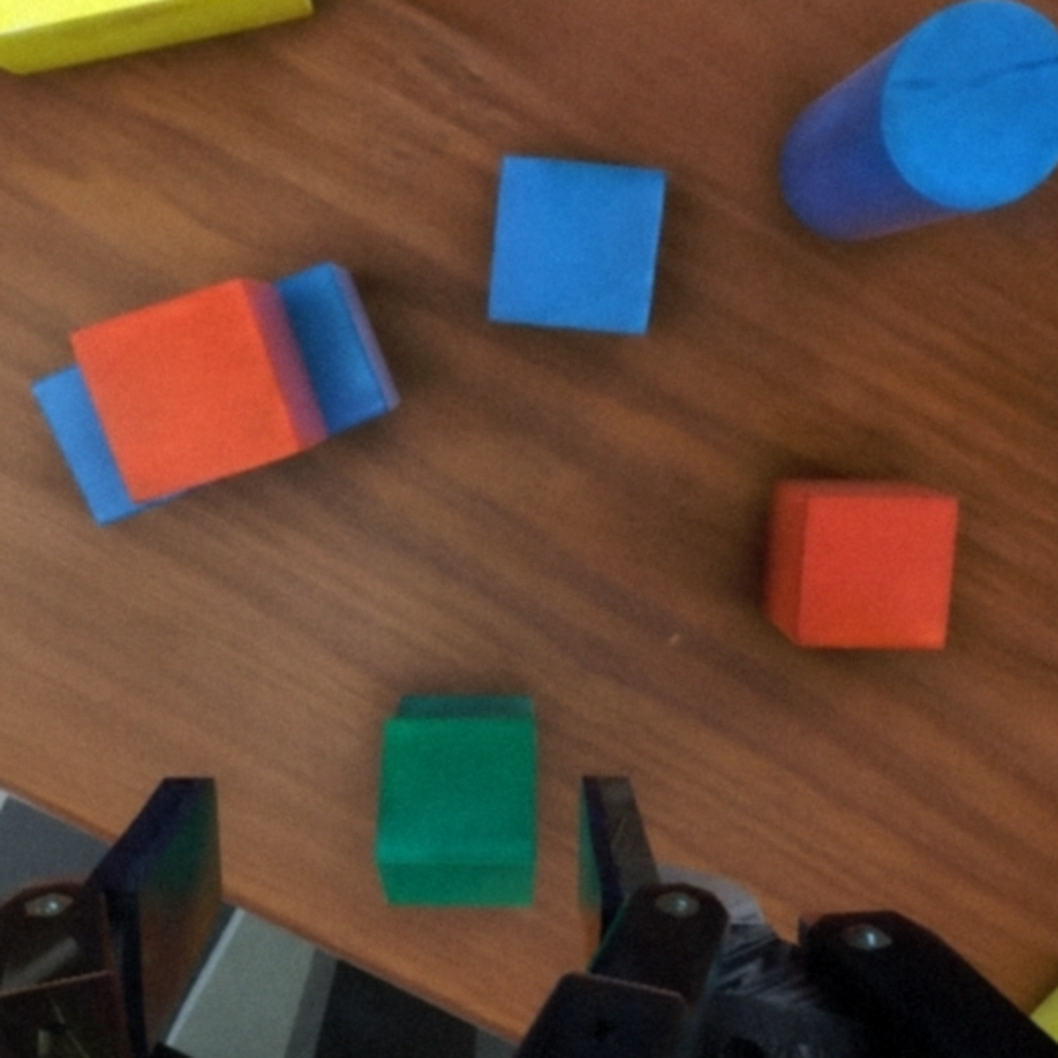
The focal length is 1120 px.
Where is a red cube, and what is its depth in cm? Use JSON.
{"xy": [157, 407], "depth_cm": 17.7}
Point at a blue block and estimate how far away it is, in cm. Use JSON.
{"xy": [346, 382], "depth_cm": 20.7}
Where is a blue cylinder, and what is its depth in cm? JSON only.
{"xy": [957, 153], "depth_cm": 16.7}
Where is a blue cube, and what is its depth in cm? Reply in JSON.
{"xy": [581, 271], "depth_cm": 20.2}
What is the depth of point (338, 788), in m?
0.255
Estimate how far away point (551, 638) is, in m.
0.248
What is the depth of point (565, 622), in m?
0.247
